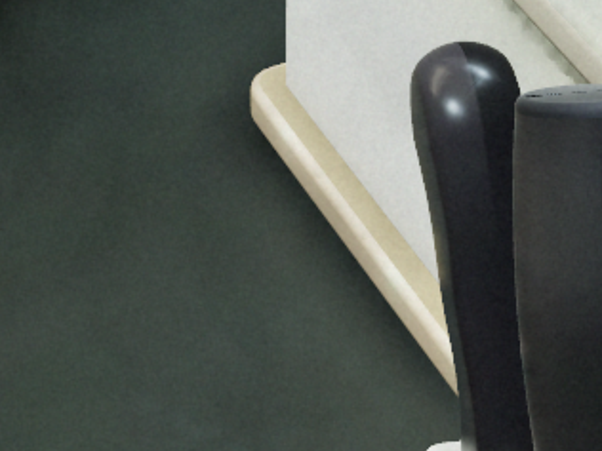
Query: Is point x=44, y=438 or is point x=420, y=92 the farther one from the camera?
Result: Point x=44, y=438.
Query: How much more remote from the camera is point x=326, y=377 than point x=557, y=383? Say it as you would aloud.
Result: Two hundred six millimetres.
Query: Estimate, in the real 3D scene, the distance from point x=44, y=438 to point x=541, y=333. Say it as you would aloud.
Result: Two hundred ten millimetres.
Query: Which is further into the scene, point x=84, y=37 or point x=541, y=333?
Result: Point x=84, y=37.
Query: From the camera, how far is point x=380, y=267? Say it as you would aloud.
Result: Four hundred sixty-five millimetres.
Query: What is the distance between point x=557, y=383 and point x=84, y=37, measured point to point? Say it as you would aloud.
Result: Two hundred ninety-eight millimetres.
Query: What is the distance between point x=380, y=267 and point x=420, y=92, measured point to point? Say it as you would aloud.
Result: One hundred eighty-four millimetres.
